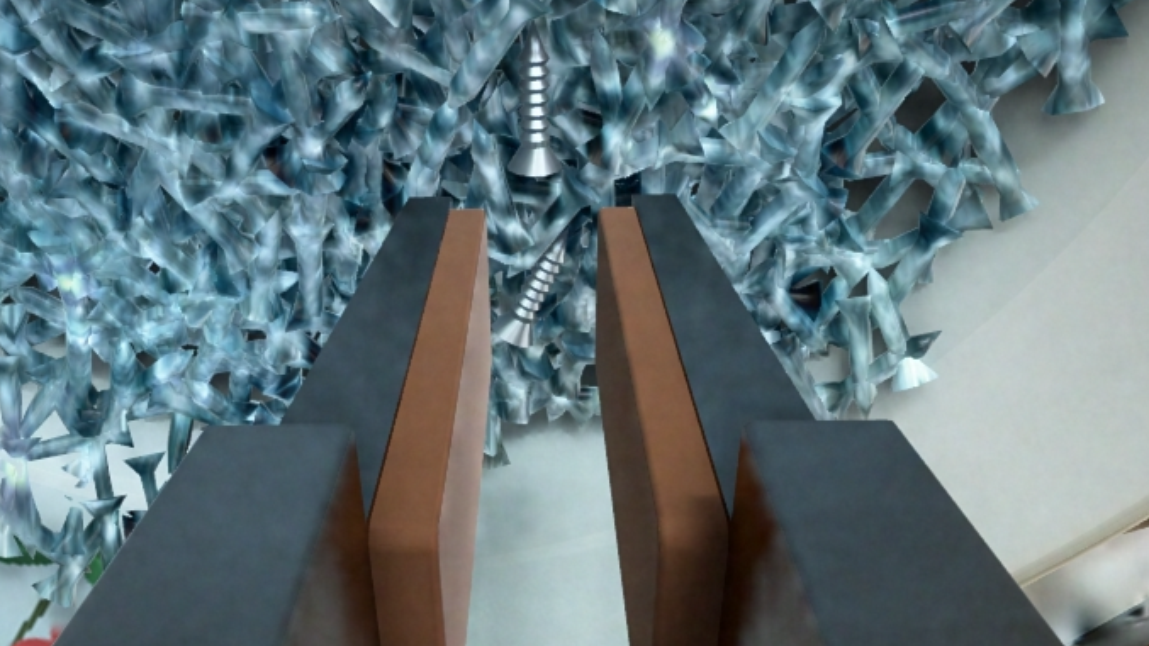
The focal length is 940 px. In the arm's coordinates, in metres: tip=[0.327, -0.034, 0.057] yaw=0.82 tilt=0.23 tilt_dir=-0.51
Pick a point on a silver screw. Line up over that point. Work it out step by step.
Silver screw: at (537, 124)
Spot straight below the gripper: (531, 181)
Offset right in the picture: about 0.000 m
Offset up in the picture: about 0.007 m
Picture right, in the arm's axes = (cos(yaw), sin(yaw)) = (cos(0.82), sin(0.82)) = (0.682, 0.731)
Picture up, in the arm's axes = (-sin(yaw), cos(yaw)) = (-0.731, 0.682)
Move = offset right * picture right + offset up * picture up = 0.000 * (0.682, 0.731) + 0.007 * (-0.731, 0.682) = (-0.005, 0.005) m
New position = tip + move = (0.327, -0.034) + (-0.005, 0.005) = (0.322, -0.029) m
Length of the move = sqrt((-0.005)^2 + 0.005^2) = 0.007 m
Lined up before moving (within 0.02 m)? 0.007 < 0.02, so yes
